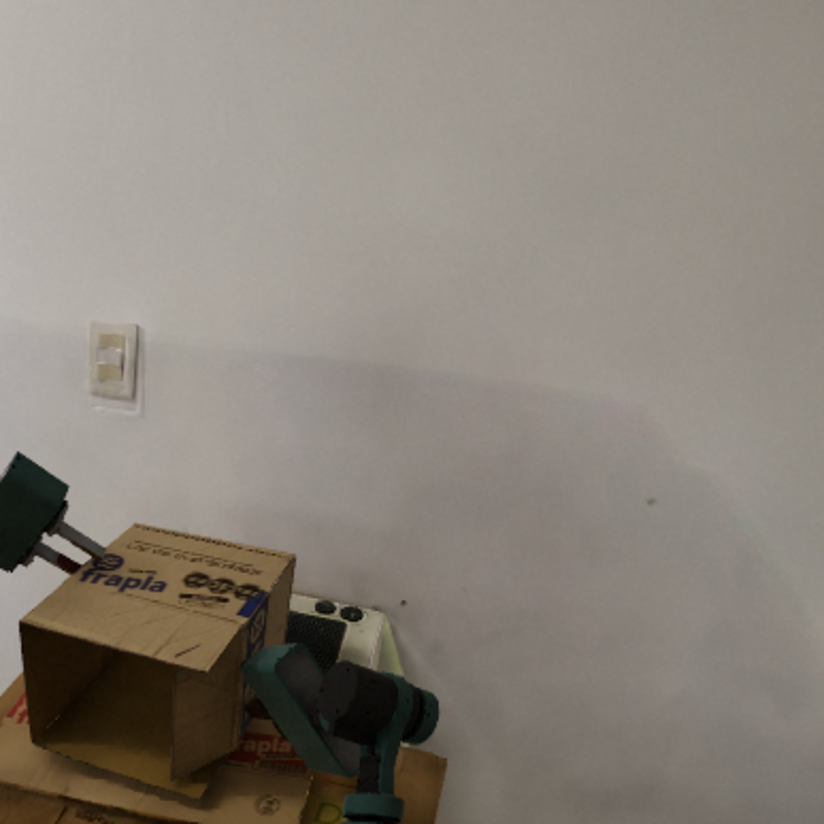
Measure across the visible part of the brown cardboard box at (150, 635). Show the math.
True size: about 31.6 cm
Endpoints: (106, 770), (185, 532)
Size in the image = sqrt((185 - 106)^2 + (770 - 532)^2) = 251 px
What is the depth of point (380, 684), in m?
0.649
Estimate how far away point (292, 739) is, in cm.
84.5
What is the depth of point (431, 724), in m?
0.671
